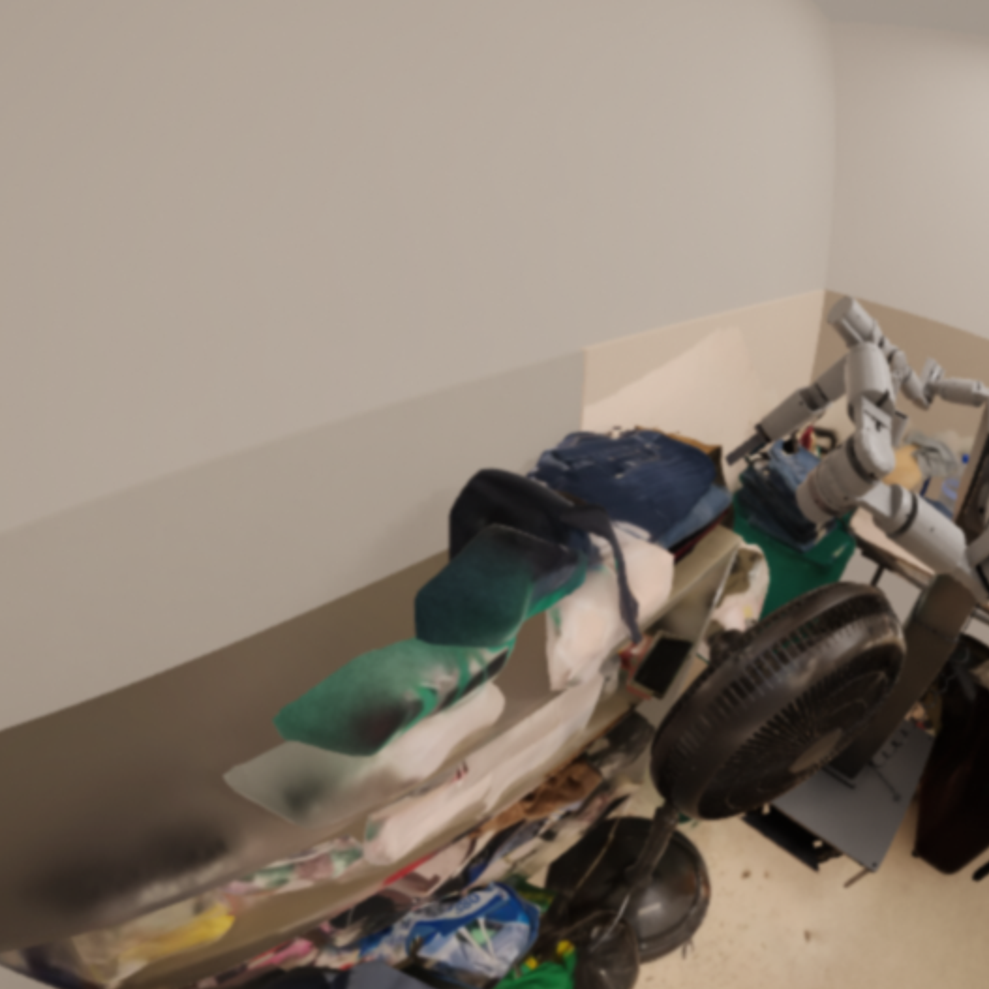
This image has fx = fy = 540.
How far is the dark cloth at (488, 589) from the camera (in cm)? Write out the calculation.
Physical span ≈ 18.1 cm
Endpoints: (422, 641), (551, 542)
Apparent span = √((551 - 422)² + (641 - 542)²) = 163 px
Depth = focal length · physical span / apparent span = 540 · 18.1 / 163 = 60.0 cm
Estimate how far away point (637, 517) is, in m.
0.742
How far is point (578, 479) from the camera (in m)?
0.829
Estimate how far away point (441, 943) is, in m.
0.773
